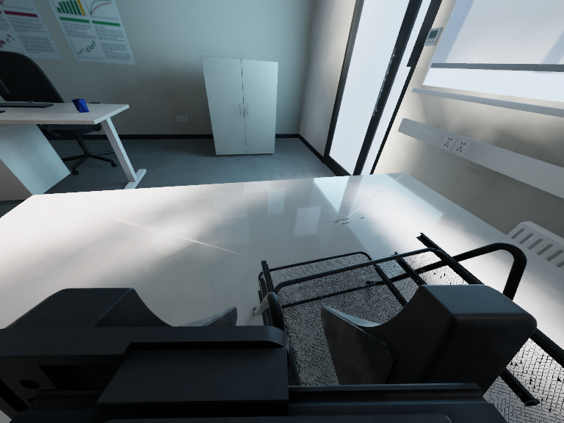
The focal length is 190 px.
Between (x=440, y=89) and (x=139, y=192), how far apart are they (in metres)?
1.842

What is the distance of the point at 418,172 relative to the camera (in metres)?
1.445

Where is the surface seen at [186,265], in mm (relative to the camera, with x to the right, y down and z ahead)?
(-251, 142, 491)

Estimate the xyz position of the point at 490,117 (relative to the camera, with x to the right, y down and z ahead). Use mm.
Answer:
(1134, -514, 1020)

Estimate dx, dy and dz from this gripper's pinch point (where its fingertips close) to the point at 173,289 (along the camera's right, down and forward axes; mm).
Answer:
(-251, 104, 290)

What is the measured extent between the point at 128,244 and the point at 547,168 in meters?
1.669

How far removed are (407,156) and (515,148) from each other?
620 millimetres

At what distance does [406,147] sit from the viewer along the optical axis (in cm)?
152.7

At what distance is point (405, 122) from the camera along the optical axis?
58.19 inches

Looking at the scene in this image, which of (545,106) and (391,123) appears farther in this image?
(391,123)

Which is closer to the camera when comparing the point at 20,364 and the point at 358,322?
the point at 20,364

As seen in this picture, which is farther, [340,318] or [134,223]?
[134,223]

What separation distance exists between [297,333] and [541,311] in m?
0.601

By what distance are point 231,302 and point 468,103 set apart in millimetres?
1629

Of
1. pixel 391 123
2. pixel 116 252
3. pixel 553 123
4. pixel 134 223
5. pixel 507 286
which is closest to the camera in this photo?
pixel 507 286

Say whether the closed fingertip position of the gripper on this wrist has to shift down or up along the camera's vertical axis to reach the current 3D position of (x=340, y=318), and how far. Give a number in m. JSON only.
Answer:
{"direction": "up", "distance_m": 0.019}

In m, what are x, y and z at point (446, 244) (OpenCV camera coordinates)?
(0.542, 0.110, 0.615)

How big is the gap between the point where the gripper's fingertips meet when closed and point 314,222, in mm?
530

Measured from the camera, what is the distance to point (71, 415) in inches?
1.21

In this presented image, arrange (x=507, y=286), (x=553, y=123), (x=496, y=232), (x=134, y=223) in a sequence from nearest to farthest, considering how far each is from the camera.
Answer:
(x=507, y=286), (x=134, y=223), (x=496, y=232), (x=553, y=123)

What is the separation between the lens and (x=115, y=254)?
19.84 inches

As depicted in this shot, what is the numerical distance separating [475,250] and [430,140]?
141.7cm

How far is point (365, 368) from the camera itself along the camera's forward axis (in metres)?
0.078

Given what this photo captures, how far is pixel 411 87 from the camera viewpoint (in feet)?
4.710

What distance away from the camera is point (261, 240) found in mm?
578

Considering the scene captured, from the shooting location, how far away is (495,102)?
971 mm

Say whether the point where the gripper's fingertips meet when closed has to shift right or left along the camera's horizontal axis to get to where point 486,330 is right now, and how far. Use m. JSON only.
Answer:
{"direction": "right", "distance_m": 0.048}
